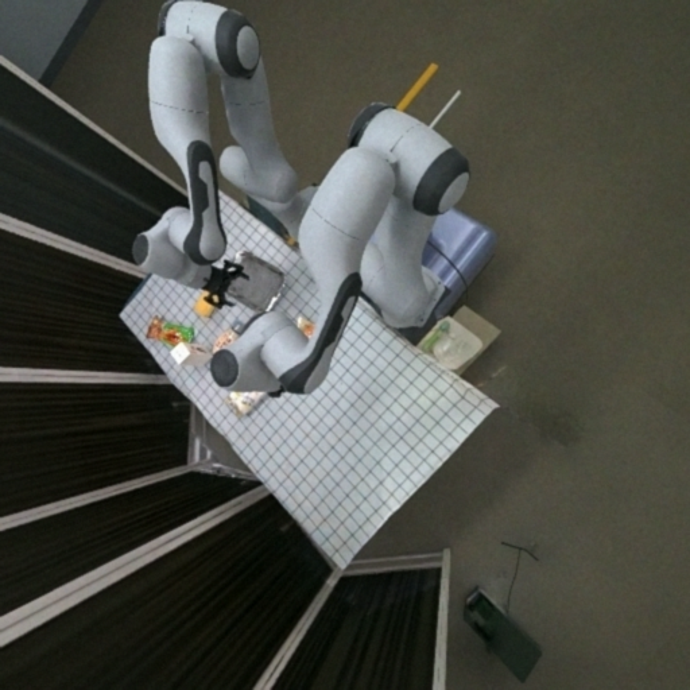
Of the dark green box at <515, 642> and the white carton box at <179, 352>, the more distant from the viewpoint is the dark green box.
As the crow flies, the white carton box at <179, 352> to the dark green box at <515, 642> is 6 feet.
